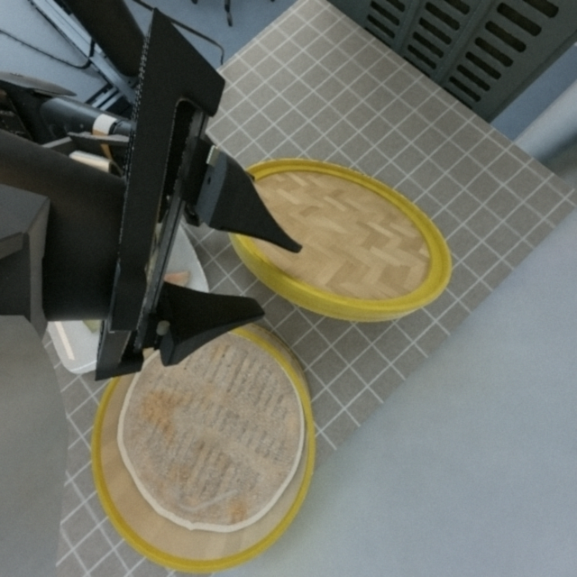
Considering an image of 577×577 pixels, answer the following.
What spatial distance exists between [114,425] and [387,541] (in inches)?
12.78

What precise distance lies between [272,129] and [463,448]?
19.80 inches

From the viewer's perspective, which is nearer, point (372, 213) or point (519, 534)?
point (519, 534)

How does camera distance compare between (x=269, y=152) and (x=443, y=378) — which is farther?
(x=269, y=152)

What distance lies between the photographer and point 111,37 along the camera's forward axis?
0.252 meters

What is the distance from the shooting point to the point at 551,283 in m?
0.213

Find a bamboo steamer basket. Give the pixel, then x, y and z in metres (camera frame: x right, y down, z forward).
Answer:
[163,544], at (-0.144, 0.297, 0.200)

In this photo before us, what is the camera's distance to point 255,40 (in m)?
0.341

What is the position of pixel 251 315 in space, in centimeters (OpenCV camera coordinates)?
(-2.8, 2.1, 13.0)

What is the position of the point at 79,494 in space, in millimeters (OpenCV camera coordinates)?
(-321, 317, 266)

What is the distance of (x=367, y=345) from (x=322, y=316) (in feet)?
0.269

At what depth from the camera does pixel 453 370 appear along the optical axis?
0.721ft

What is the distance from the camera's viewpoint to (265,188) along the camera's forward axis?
22.4 centimetres

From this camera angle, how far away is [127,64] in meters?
0.280

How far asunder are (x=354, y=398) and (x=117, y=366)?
0.286 metres

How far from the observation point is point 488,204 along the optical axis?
28.5 centimetres

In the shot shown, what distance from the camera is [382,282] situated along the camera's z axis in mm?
169

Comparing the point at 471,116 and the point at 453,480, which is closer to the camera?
the point at 453,480
